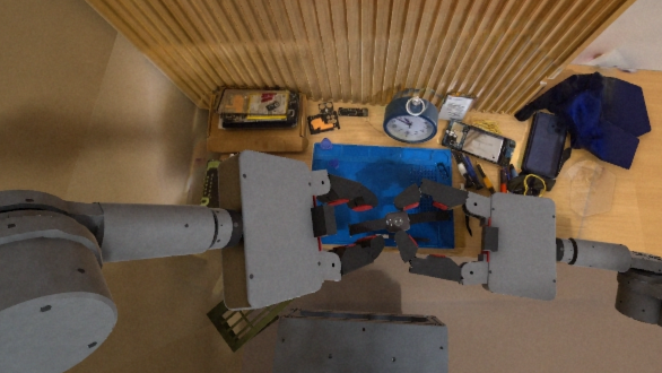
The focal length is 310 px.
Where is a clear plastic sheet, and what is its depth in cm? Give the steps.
Pixel: (592, 179)
Opposite edges: (590, 160), (595, 213)
Apparent size = sqrt((595 - 590)**2 + (213 - 160)**2) = 53 px
Actual size ~ 12.5 cm
Distance = focal length * actual size / apparent size = 310 * 12.5 / 53 = 73.1 cm
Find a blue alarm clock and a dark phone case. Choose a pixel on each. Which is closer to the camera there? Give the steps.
Blue alarm clock: at (423, 118), depth ~ 63.0 cm
Dark phone case: at (545, 146), depth ~ 74.6 cm
Depths: 63.0 < 74.6
Answer: blue alarm clock
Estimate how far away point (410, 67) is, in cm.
60.6
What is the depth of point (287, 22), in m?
0.518
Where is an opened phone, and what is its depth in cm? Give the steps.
Pixel: (455, 132)
Opposite edges: (445, 131), (512, 154)
Apparent size = sqrt((512 - 445)**2 + (154 - 131)**2) = 71 px
Actual size ~ 16.5 cm
Distance = focal length * actual size / apparent size = 310 * 16.5 / 71 = 72.0 cm
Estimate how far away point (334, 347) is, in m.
0.930
